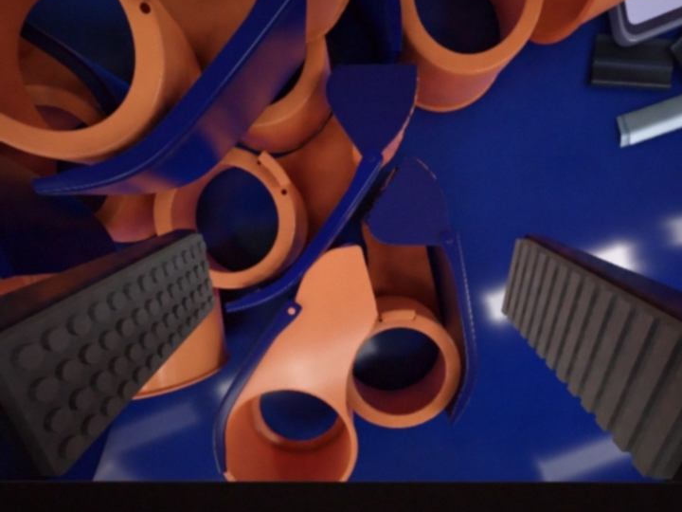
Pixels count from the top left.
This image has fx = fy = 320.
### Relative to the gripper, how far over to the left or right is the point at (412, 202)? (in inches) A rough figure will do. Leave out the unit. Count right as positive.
1

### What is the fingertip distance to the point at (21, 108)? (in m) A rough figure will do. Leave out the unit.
0.16

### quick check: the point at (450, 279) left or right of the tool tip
right

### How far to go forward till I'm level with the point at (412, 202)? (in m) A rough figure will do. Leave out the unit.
0.07

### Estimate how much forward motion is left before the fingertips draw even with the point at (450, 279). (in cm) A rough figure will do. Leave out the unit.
9

